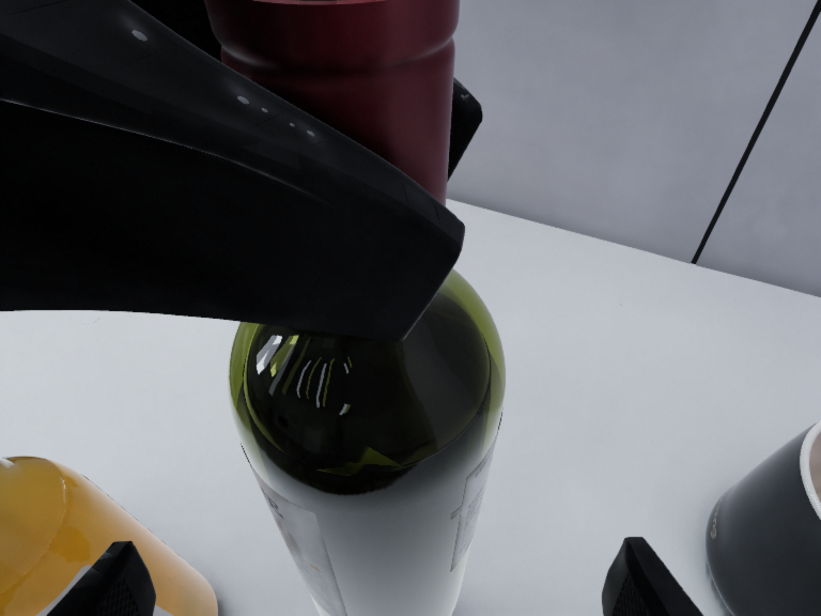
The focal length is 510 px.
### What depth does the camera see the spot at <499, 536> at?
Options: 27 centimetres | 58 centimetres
27 centimetres

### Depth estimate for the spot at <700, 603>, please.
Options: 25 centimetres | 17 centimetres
25 centimetres

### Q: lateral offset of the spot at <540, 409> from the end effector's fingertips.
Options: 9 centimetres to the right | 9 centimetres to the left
9 centimetres to the right

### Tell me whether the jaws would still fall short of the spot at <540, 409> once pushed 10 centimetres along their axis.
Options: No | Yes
Yes

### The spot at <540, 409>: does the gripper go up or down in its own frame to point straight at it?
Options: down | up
down

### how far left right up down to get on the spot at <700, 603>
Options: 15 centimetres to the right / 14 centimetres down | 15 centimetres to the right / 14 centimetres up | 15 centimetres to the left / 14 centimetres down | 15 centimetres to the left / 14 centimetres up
15 centimetres to the right / 14 centimetres down

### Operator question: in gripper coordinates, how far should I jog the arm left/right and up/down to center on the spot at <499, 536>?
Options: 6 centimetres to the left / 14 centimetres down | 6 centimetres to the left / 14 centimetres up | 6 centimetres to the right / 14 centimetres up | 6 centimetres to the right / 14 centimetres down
6 centimetres to the right / 14 centimetres down

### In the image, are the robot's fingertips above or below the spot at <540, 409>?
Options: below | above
below

